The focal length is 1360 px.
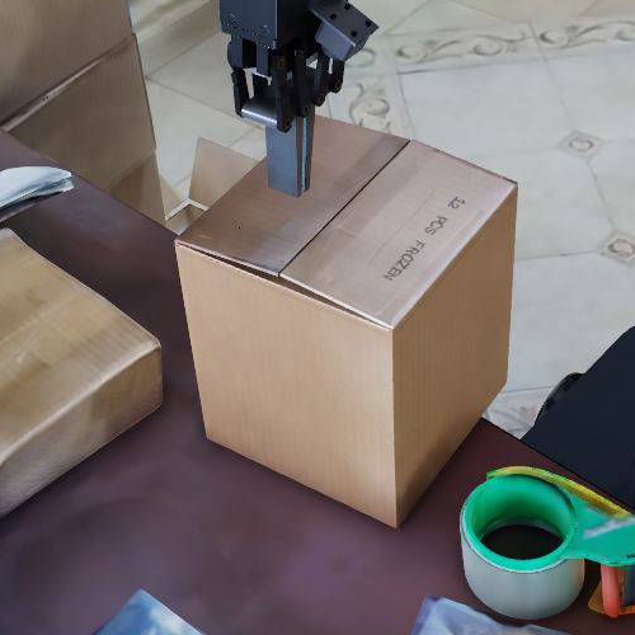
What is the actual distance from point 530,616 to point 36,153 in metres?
0.700

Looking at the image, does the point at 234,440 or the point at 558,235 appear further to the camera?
the point at 558,235

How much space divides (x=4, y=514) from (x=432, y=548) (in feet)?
1.035

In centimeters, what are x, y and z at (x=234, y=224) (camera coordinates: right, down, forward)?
(-5.6, -6.3, 91.9)

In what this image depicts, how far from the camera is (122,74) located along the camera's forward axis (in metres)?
1.608

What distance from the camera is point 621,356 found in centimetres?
173.3

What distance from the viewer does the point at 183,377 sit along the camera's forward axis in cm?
110.1

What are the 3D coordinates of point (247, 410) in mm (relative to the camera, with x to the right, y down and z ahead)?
(-52, 68, 994)

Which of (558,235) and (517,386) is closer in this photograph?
(517,386)

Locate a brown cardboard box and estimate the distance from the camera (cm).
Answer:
(340, 281), 86.8 cm

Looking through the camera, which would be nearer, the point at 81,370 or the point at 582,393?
the point at 81,370

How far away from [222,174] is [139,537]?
1202 mm

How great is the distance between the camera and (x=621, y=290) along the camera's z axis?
223.0 cm

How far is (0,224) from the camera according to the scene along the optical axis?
1260 millimetres

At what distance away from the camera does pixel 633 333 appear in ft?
5.780

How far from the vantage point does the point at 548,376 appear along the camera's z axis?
2097 millimetres

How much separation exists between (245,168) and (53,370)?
3.659ft

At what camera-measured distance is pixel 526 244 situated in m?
2.327
